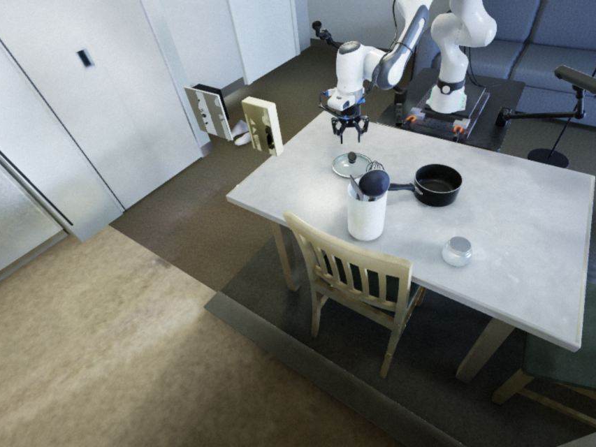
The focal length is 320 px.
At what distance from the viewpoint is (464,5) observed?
112.7 cm

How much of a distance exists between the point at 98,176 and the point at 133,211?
350mm

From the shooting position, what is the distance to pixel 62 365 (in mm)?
1716

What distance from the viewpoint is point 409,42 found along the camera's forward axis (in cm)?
96.4

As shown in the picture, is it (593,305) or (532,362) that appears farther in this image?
(593,305)

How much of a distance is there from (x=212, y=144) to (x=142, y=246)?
1.13 meters

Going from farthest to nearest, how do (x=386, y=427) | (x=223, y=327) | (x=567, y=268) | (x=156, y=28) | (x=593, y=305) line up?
(x=156, y=28), (x=223, y=327), (x=386, y=427), (x=593, y=305), (x=567, y=268)

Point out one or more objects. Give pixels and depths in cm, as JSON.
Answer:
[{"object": "wooden chair", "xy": [363, 272], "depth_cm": 98.7}, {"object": "closet door", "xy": [137, 95], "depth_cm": 224.8}, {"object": "small round container", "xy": [446, 255], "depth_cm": 94.2}, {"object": "black ladle", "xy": [372, 184], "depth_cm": 80.1}, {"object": "black pot", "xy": [430, 188], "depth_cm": 118.0}]

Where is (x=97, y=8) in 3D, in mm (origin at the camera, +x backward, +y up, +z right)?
(-1900, 1215, -1126)

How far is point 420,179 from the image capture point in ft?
3.94

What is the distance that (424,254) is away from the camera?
987mm

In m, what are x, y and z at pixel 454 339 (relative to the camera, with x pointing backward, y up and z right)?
(-1.525, -0.571, 0.774)

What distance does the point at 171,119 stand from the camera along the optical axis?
8.249ft

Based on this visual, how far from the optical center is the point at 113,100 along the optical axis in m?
2.14

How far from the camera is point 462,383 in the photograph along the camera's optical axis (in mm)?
1387

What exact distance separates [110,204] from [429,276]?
226.8cm

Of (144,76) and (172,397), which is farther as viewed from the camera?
(144,76)

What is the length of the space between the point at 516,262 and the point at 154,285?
1872 mm
